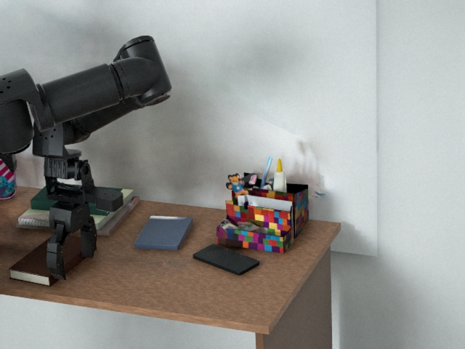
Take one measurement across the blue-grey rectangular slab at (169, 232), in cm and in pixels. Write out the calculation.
Actual size ≈ 10.8 cm
Edges: (141, 231), (187, 234)
Size in pixels = sqrt((187 - 141)^2 + (234 - 231)^2) = 46 px
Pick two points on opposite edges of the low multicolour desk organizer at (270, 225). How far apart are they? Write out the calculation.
Actual size ≈ 11.9 cm
Edges: (252, 248), (260, 197)
Size in pixels = sqrt((260 - 252)^2 + (248 - 197)^2) = 52 px
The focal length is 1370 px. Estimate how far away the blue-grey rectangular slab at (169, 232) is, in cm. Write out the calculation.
Distance = focal length * actual size / size in pixels = 1370 * 10.8 / 46 = 321.7 cm
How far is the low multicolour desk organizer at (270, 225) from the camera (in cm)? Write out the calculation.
Distance = focal length * actual size / size in pixels = 1370 * 11.9 / 52 = 313.5 cm
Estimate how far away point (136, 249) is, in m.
3.119
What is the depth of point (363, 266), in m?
3.253
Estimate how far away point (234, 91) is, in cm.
319.1
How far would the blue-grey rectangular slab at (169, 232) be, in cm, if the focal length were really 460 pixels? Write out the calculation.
Distance = focal length * actual size / size in pixels = 460 * 10.8 / 46 = 108.0 cm
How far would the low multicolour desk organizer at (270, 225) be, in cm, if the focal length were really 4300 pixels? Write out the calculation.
Distance = focal length * actual size / size in pixels = 4300 * 11.9 / 52 = 984.0 cm
